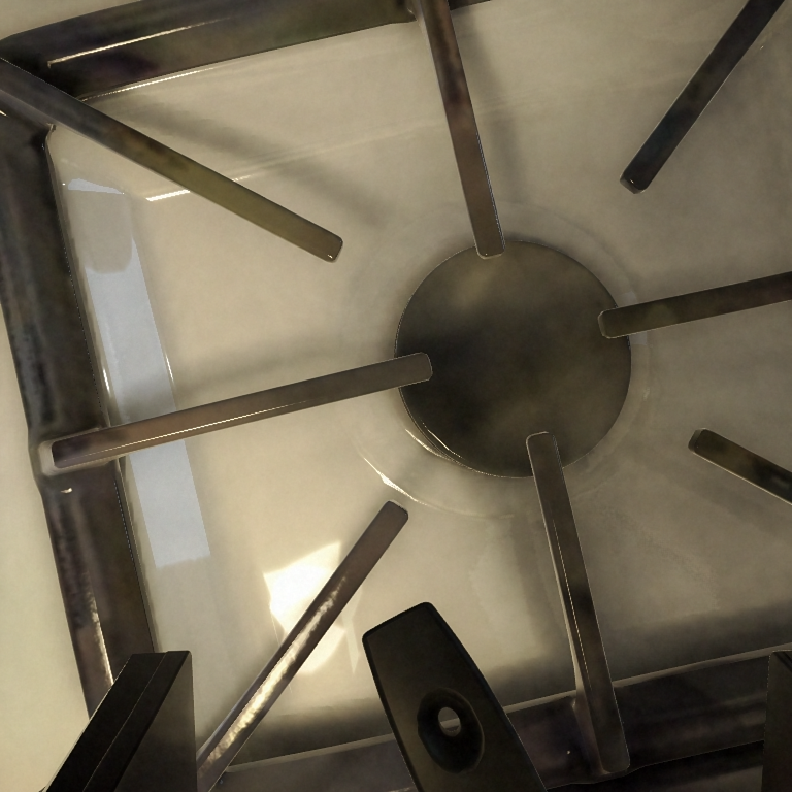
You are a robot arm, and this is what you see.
Where's the burner grate located at (129, 35) relative to you, gripper frame, all three ways? Use mm. Leave out the unit. Use signs: + is left and down and forward. Answer: 83, -113, 154
Where's the pot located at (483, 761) relative to you, gripper frame, all three ways? Use mm. Leave out the unit. Use signs: + is left and down and forward. Answer: -6, 38, 47
Where's the surface at (691, 404) relative to you, gripper frame, all three ways? Use mm. Leave out the unit. Count left and down and forward as positive. Answer: -80, -8, 165
Where's the surface at (256, 79) relative to you, gripper frame, all three ways? Use mm. Leave out the unit. Use signs: + is left and down and forward. Answer: 50, -103, 164
Where's the surface at (59, 153) relative to you, gripper frame, all three ways? Use mm. Leave out the unit. Use signs: + is left and down and forward. Answer: 107, -82, 160
